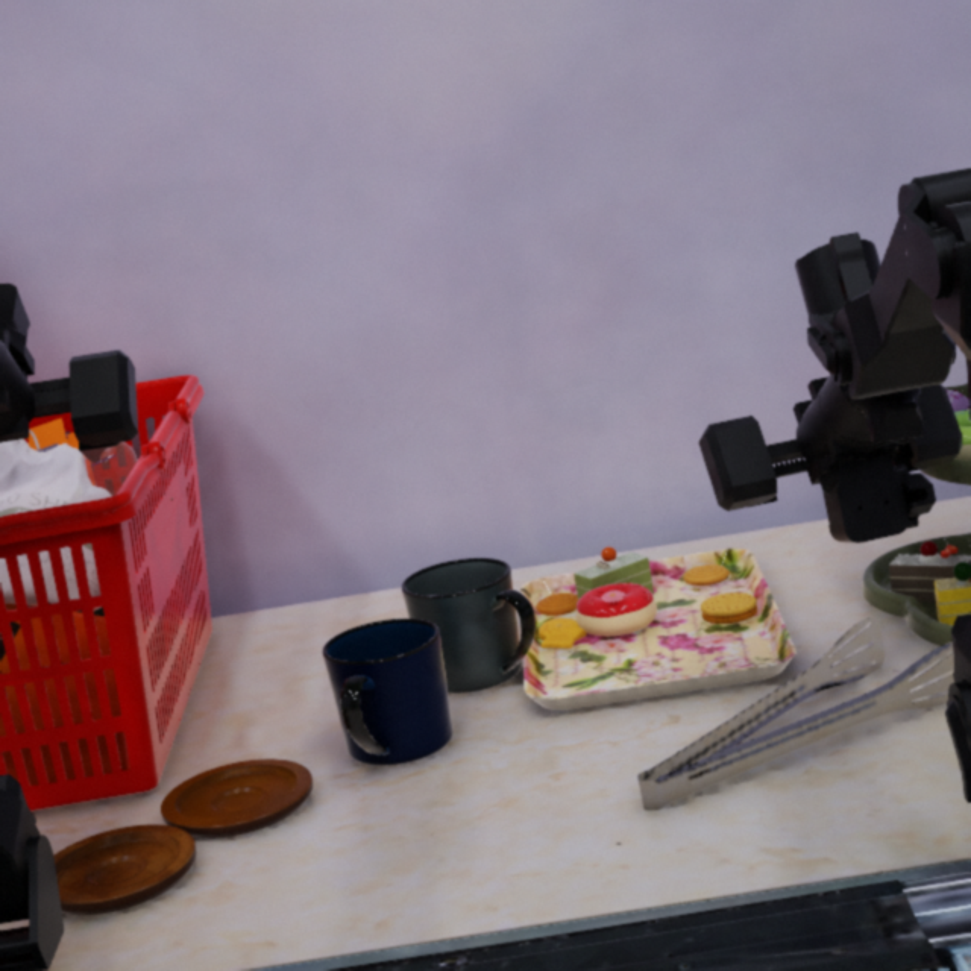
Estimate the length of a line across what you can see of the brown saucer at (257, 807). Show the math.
Physical size ≈ 11.1 cm
Edges: (162, 817), (312, 780)
Size in pixels = √((312 - 162)² + (817 - 780)²) = 154 px
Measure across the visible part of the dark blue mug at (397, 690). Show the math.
Physical size ≈ 8.5 cm
Edges: (335, 703), (445, 681)
Size in pixels = √((445 - 335)² + (703 - 681)²) = 112 px
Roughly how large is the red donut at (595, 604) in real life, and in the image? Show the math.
Physical size ≈ 6.8 cm
Edges: (576, 609), (656, 609)
Size in pixels = 656 - 576 = 80 px
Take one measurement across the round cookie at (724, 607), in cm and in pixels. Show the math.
Physical size ≈ 4.7 cm
Edges: (700, 607), (757, 607)
Size in pixels = 757 - 700 = 57 px
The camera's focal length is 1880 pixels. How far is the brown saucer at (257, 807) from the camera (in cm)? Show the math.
Depth = focal length × physical size / size in pixels = 1880 × 11.1 / 154 = 135.5 cm
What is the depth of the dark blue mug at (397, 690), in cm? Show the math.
Depth = focal length × physical size / size in pixels = 1880 × 8.5 / 112 = 142.7 cm
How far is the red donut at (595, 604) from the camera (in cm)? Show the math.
Depth = focal length × physical size / size in pixels = 1880 × 6.8 / 80 = 159.8 cm
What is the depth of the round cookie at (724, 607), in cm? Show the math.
Depth = focal length × physical size / size in pixels = 1880 × 4.7 / 57 = 155.0 cm
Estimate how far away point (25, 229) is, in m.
1.763
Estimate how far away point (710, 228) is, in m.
1.765
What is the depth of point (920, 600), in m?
1.550
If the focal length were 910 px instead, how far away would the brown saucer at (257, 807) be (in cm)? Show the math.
Depth = focal length × physical size / size in pixels = 910 × 11.1 / 154 = 65.6 cm
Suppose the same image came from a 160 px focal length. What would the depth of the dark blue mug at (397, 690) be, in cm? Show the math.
Depth = focal length × physical size / size in pixels = 160 × 8.5 / 112 = 12.1 cm
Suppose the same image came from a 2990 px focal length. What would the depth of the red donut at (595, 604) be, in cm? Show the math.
Depth = focal length × physical size / size in pixels = 2990 × 6.8 / 80 = 254.2 cm
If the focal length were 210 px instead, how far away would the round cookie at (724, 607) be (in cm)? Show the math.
Depth = focal length × physical size / size in pixels = 210 × 4.7 / 57 = 17.3 cm
